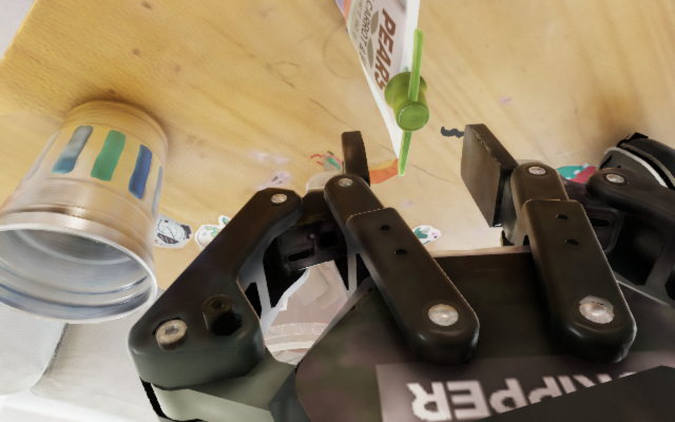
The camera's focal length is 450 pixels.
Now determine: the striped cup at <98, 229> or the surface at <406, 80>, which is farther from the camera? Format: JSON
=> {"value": "striped cup at <98, 229>"}
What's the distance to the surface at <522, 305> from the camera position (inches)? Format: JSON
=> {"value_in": 3.3}
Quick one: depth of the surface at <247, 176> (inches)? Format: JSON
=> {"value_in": 14.4}
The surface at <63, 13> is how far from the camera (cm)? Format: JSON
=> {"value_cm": 25.7}
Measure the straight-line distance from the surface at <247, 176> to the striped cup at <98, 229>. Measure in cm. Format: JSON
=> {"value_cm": 15.2}
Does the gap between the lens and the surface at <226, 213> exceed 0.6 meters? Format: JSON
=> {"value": false}
